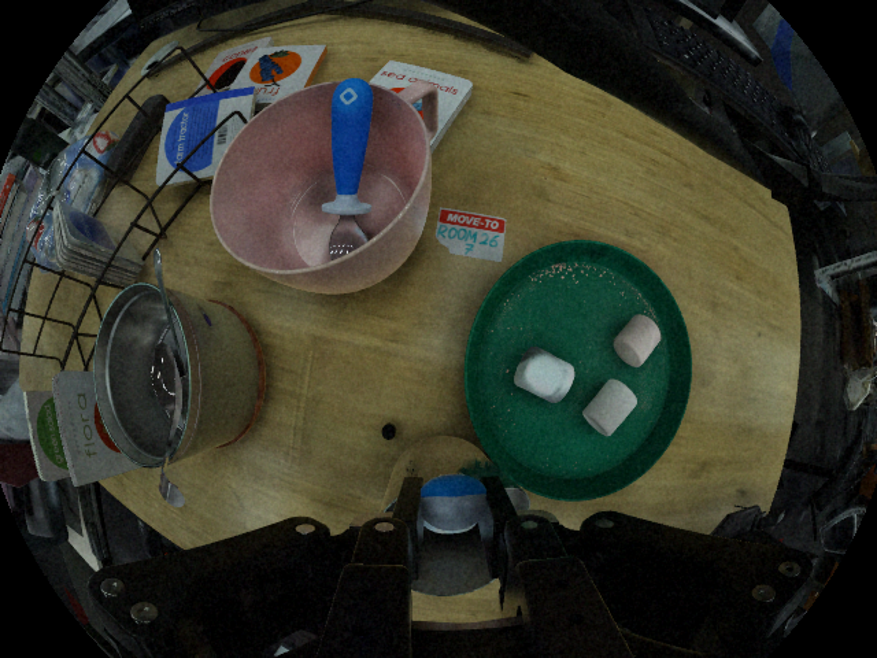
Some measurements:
Q1. Is it the utensil near (441,514) or the marshmallow near (598,411) that's closer to the camera?
A1. the utensil

Q2. width of the white marshmallow near (535,369)? Roughly is fine.
A2. 3 centimeters

Q3. So how far away from us is the black keyboard near (669,55) in this picture? Roughly is fine.
A3. 19 centimeters

